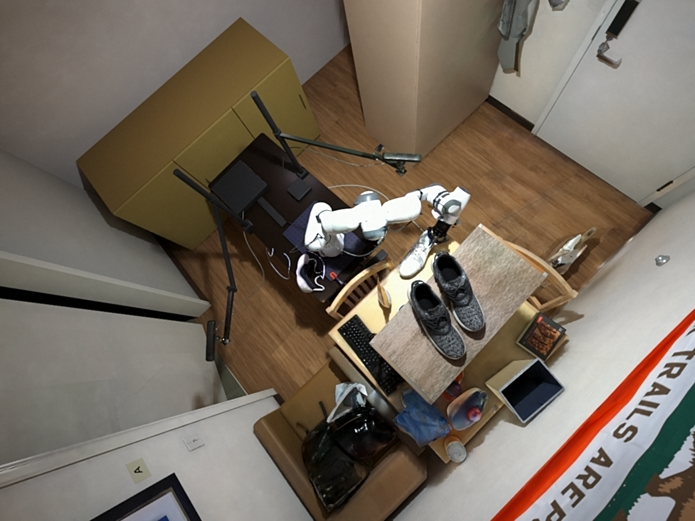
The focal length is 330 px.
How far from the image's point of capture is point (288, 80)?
2415 millimetres

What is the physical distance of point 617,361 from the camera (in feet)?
3.925

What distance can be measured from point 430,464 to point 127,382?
5.721ft

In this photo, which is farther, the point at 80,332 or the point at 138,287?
the point at 138,287

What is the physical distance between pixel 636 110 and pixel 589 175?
26.00 inches

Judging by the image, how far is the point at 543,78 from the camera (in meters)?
2.370

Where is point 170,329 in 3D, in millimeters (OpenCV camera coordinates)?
(-1280, 501, 2413)

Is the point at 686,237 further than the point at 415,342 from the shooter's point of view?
Yes

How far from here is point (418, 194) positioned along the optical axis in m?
1.585

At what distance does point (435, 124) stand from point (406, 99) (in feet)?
1.499

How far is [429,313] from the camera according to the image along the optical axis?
1119 millimetres

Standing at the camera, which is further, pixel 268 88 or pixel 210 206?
pixel 210 206

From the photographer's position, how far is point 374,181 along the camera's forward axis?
2.937 metres

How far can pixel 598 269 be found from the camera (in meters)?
2.392

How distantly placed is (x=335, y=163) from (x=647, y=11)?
84.77 inches

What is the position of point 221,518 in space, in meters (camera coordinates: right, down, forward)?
(-0.497, 1.018, 1.316)

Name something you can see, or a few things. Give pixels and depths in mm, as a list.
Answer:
- grey plastic mailer bag [343, 391]: 1985 mm
- shoe [449, 339]: 1131 mm
- open rectangular box [518, 380]: 1678 mm
- wooden chair [344, 291]: 1846 mm

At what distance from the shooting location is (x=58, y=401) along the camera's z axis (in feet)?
4.767
